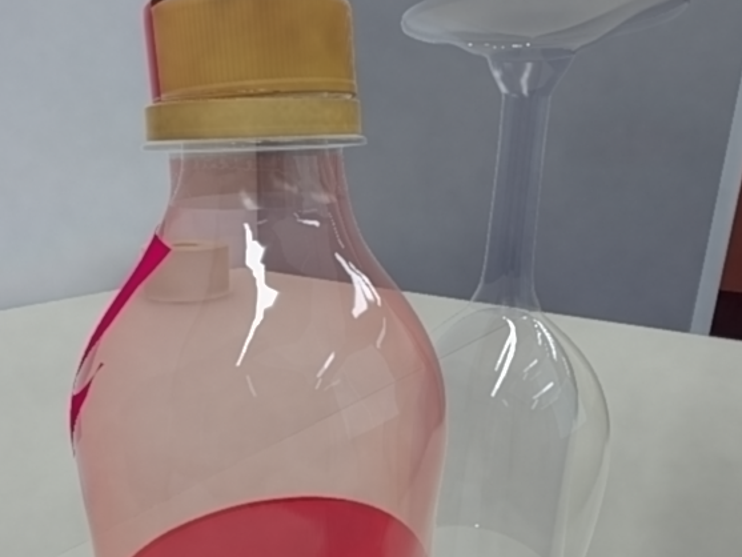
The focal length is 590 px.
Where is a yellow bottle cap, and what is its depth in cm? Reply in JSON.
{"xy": [253, 16], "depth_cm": 7.0}
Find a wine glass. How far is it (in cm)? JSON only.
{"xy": [520, 523], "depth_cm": 16.2}
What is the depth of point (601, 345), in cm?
46.8
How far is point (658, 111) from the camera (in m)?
0.57
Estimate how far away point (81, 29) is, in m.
0.61
